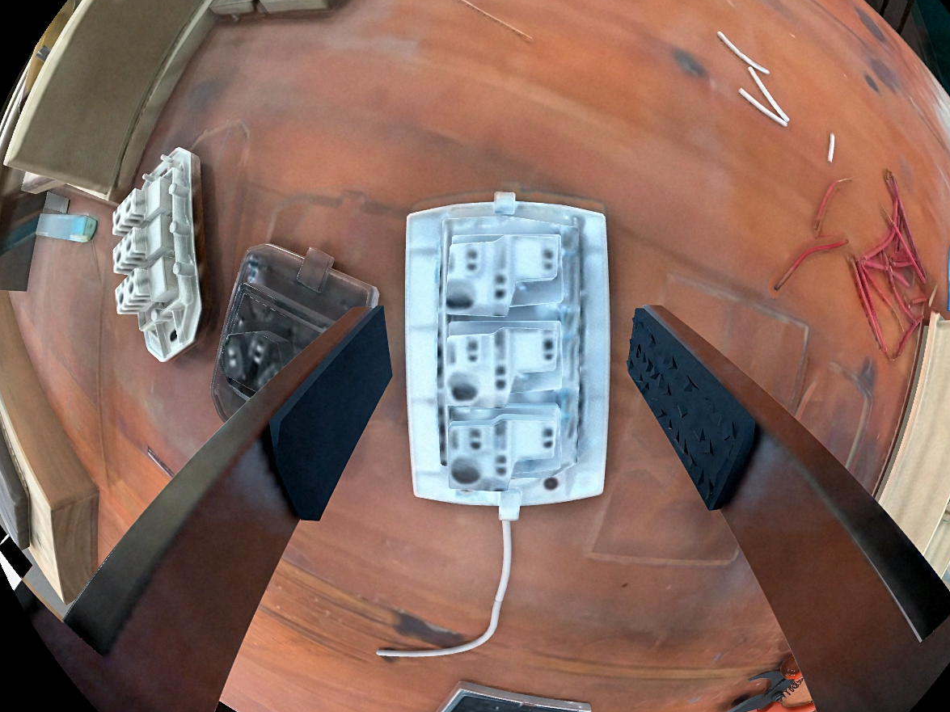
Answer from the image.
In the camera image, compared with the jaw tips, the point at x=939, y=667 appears lower.
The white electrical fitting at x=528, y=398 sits 0.033 m from the gripper's fingertips.
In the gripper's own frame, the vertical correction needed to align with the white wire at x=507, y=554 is 0.100 m down.
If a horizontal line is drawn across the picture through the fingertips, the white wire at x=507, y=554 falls below it.
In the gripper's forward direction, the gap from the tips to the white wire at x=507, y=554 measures 0.008 m.
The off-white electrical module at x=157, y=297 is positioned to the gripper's left.
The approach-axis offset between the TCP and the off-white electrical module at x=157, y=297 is 0.025 m.
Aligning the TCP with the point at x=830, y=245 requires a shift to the right.
